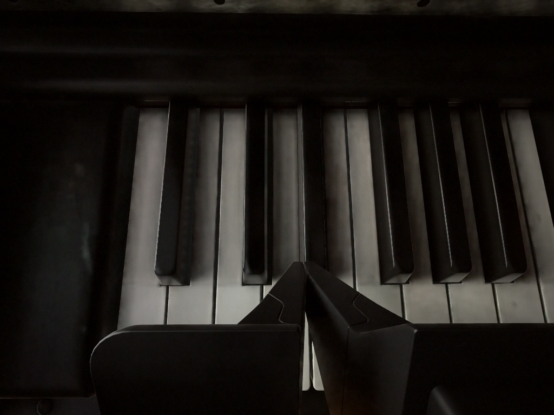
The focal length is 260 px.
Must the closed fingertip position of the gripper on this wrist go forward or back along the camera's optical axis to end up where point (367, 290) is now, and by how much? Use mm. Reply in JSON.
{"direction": "forward", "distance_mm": 22}

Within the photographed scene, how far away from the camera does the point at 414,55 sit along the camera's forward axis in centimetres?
11.5

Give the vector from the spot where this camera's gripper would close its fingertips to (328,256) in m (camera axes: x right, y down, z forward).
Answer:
(0.016, -0.003, 0.025)

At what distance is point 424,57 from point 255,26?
0.246ft

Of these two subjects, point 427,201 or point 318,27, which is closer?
point 318,27

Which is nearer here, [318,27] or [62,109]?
[318,27]

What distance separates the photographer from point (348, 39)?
0.11 metres

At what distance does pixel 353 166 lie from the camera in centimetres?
14.4

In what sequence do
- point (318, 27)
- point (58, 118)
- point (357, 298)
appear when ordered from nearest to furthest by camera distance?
point (357, 298) → point (318, 27) → point (58, 118)

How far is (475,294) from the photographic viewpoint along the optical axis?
0.13 metres

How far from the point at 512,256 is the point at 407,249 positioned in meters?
0.05

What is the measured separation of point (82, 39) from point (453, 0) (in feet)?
0.49

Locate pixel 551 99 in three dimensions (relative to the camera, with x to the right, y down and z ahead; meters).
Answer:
(0.141, -0.056, 0.135)

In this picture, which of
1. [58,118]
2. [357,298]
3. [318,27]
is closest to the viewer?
[357,298]

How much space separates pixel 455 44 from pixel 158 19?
128mm

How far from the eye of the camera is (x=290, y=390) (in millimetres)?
37

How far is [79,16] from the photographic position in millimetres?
107

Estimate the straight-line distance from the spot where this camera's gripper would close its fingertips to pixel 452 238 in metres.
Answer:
0.08

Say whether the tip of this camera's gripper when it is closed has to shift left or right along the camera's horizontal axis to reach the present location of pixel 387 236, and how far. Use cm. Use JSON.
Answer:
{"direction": "right", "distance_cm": 4.4}

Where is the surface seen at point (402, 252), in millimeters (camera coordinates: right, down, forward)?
(60, 21, 124)

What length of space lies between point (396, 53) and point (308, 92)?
0.04 m

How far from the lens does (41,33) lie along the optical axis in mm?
112

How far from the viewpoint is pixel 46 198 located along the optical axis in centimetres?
12.6

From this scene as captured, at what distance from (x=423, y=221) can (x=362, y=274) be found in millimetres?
44

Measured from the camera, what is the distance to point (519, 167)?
0.15 meters

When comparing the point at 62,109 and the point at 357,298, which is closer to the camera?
the point at 357,298

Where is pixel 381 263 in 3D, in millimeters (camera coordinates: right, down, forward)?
(53, 29, 134)
